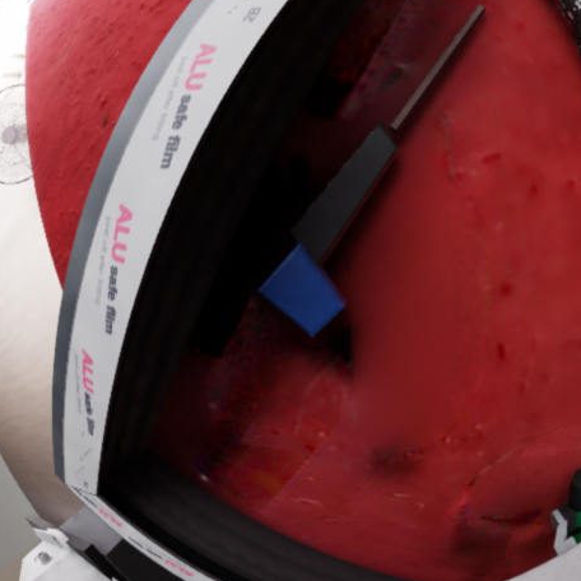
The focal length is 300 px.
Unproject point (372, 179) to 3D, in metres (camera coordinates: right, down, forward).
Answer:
(0.034, -0.046, 0.114)

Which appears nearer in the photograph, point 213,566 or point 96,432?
point 96,432

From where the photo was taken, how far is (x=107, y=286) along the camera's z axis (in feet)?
0.30

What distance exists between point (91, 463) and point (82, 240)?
0.11m

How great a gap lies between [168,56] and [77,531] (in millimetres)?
453

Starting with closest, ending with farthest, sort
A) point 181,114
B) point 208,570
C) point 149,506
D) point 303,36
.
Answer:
point 181,114 → point 303,36 → point 208,570 → point 149,506

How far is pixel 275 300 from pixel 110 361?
7.2 centimetres

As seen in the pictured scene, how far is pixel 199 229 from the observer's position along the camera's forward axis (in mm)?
122

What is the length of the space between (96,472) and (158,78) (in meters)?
0.19

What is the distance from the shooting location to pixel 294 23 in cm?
9.2

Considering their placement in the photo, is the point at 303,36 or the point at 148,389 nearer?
the point at 303,36

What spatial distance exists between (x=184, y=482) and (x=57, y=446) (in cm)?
9.1

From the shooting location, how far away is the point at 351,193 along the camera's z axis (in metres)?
0.12

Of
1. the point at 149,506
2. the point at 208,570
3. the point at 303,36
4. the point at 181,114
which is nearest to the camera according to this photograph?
the point at 181,114

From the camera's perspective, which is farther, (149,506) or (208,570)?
(149,506)

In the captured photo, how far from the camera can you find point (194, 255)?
12.9cm

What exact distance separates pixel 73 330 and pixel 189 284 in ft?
0.19

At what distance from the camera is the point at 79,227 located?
100mm

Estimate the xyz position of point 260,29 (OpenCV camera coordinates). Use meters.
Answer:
(-0.009, -0.081, 0.067)

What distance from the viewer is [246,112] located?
104mm

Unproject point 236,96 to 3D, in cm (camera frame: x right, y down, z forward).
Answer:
(-2.0, -7.5, 9.6)

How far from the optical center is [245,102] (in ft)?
0.34

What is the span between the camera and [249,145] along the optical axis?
0.12 metres
